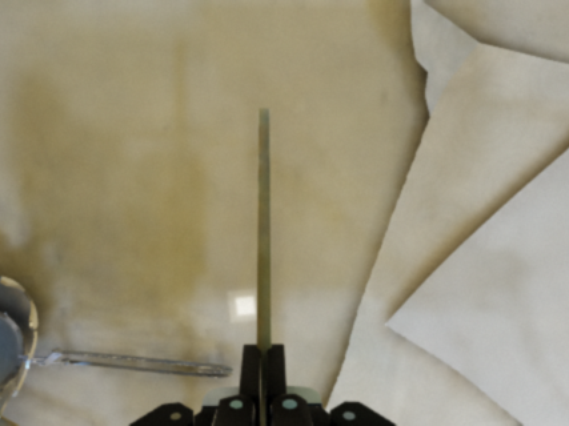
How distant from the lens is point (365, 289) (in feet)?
0.836

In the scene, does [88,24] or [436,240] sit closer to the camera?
[88,24]

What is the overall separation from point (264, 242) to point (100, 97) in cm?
11.9

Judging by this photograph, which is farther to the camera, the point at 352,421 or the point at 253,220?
the point at 253,220

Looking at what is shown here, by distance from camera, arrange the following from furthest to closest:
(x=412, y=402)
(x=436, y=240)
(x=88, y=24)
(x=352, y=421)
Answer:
1. (x=412, y=402)
2. (x=436, y=240)
3. (x=88, y=24)
4. (x=352, y=421)

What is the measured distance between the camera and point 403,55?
9.12 inches

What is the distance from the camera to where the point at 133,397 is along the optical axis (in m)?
0.269

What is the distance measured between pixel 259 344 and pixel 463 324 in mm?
124

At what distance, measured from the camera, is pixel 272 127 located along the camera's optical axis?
237 millimetres

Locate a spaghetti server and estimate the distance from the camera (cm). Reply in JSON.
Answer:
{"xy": [1, 300], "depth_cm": 24.4}

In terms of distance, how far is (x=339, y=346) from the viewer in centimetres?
26.6

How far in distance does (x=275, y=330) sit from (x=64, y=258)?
119mm

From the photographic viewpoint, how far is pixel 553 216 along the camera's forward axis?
23.9cm

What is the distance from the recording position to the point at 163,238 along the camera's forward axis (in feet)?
0.814

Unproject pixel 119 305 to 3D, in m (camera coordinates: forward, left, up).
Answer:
(0.256, 0.090, -0.050)

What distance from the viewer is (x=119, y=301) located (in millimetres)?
255

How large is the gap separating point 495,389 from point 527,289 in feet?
0.199

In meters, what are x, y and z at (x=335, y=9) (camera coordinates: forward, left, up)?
(0.226, -0.024, 0.096)
